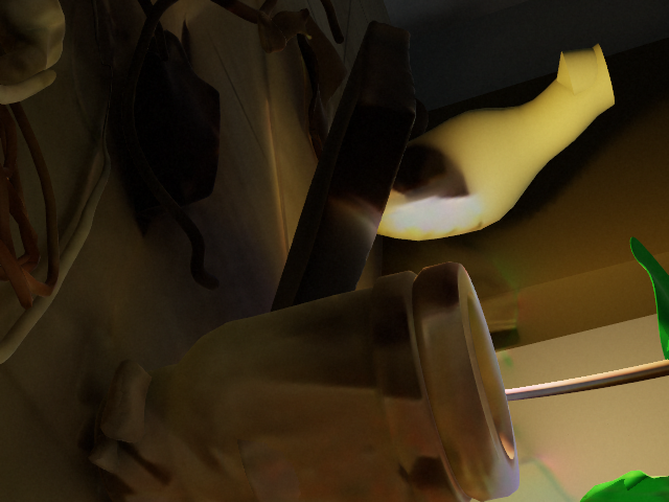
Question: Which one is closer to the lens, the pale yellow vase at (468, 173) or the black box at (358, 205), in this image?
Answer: black box

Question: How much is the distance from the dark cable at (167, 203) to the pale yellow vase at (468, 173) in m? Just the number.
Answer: 0.476

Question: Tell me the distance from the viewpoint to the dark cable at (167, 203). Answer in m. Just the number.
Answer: 0.427

